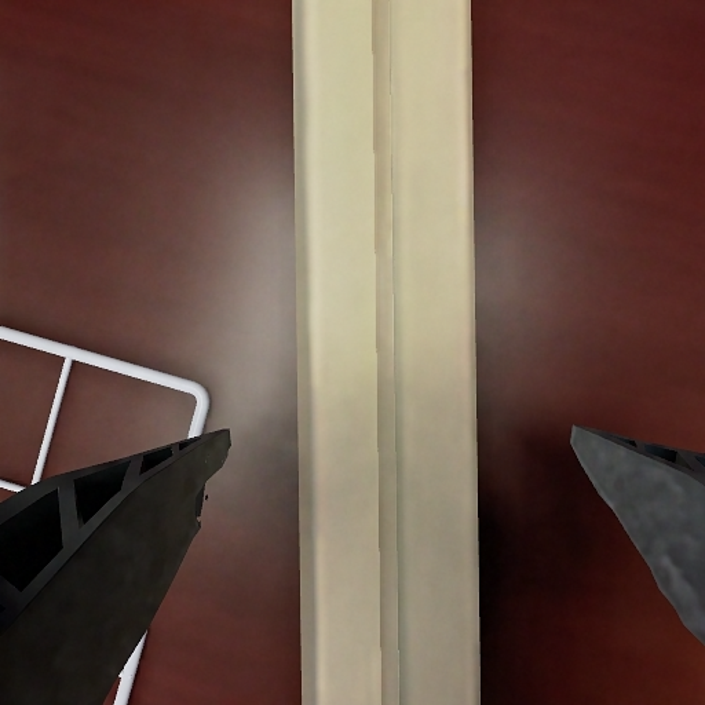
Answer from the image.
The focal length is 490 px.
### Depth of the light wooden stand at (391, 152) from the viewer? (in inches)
5.6 inches

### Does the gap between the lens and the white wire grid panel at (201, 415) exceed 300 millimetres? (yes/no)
no

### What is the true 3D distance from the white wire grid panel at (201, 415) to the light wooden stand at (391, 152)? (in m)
0.103 metres

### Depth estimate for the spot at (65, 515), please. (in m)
0.066 metres

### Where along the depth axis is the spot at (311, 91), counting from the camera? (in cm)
14.3 centimetres

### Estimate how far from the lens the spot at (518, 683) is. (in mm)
162 millimetres

